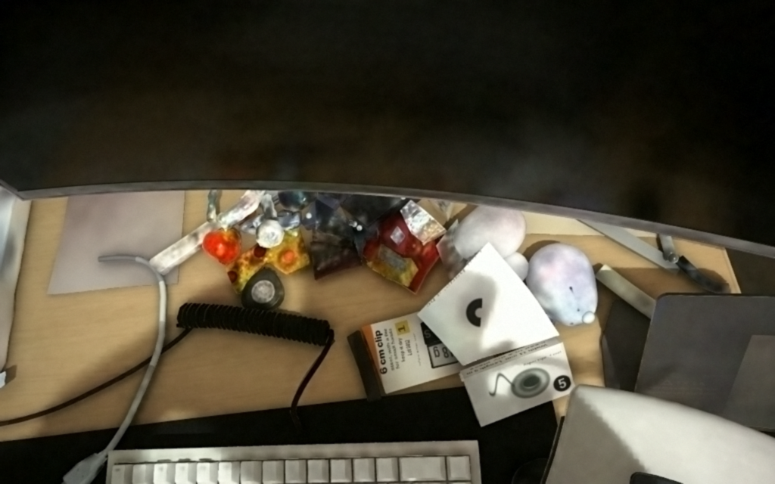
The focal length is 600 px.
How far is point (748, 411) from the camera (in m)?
0.477
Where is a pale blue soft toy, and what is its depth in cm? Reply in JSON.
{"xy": [549, 280], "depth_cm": 52.0}
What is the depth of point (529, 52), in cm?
32.1
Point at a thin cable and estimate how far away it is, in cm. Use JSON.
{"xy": [123, 375], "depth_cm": 58.6}
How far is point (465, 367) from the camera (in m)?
0.537
